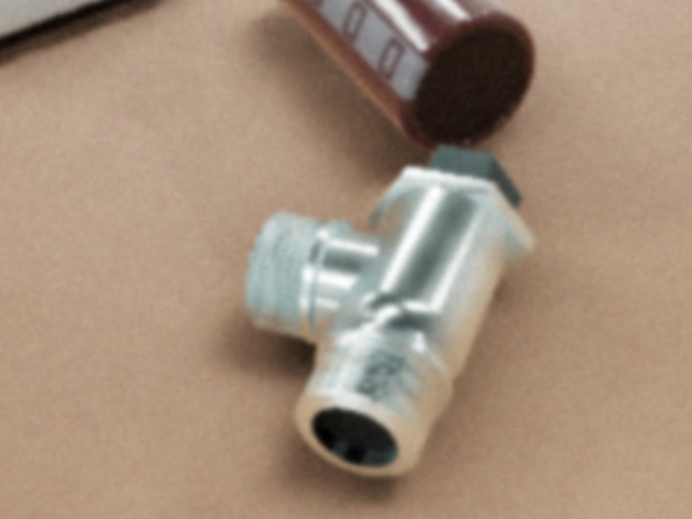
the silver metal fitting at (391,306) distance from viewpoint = 21.4 cm
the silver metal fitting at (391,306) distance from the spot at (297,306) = 1.9 cm
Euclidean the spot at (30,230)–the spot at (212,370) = 5.4 cm
